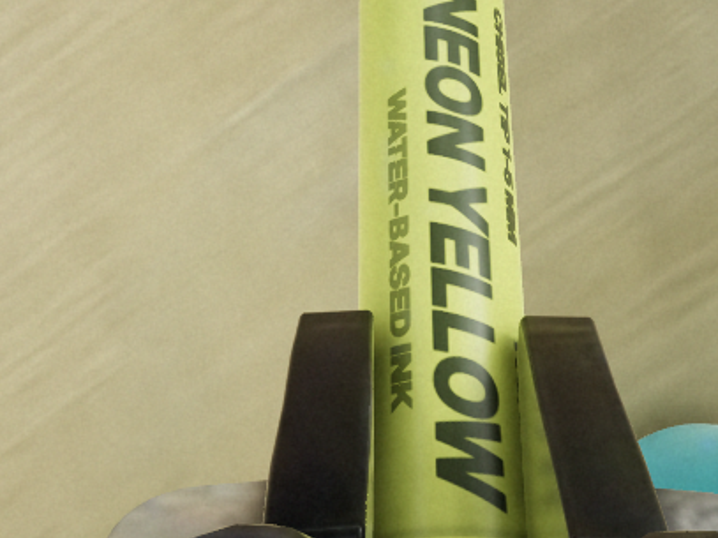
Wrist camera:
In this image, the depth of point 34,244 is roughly two hundred seventy-one millimetres.
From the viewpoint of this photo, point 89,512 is two hundred seventy-four millimetres away.
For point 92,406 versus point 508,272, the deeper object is point 92,406.
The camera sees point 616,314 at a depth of three hundred two millimetres.
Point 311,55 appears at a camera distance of two hundred eighty-four millimetres.
